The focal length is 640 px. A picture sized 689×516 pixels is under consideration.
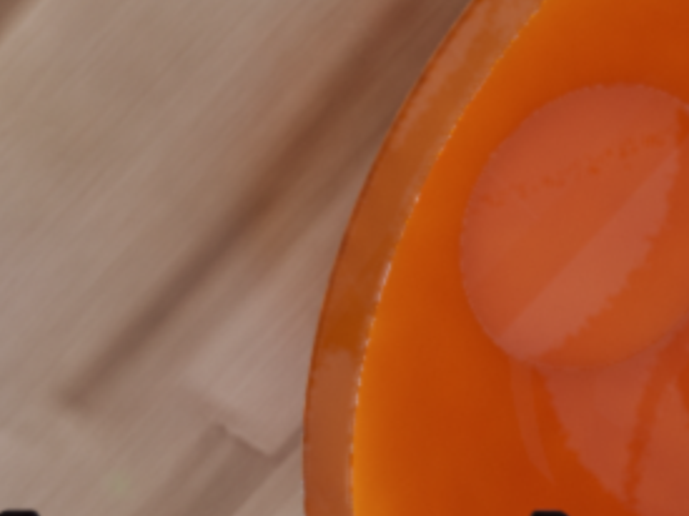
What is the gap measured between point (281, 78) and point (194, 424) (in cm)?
10.7

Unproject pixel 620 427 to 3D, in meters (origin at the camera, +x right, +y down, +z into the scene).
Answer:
(0.092, 0.055, 0.219)

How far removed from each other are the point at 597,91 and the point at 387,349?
101 mm

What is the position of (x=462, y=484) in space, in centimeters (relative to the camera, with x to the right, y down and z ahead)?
(3.3, 6.2, 18.4)

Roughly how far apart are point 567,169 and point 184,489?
155 millimetres

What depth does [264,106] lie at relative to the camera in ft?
0.570

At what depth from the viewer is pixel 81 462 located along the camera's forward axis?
19.9cm

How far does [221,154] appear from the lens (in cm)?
17.6

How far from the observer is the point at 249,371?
0.201 meters

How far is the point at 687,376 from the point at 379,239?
0.180 m

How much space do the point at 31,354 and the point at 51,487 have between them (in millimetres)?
43

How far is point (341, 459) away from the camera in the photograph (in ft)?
0.325

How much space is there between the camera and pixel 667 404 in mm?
221

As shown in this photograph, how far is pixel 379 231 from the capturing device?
88mm

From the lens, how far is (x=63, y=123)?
16.5cm

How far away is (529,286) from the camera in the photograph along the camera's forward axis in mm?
207

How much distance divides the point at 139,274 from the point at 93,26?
67 mm

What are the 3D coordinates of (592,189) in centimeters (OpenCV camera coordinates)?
(7.9, -2.2, 19.9)
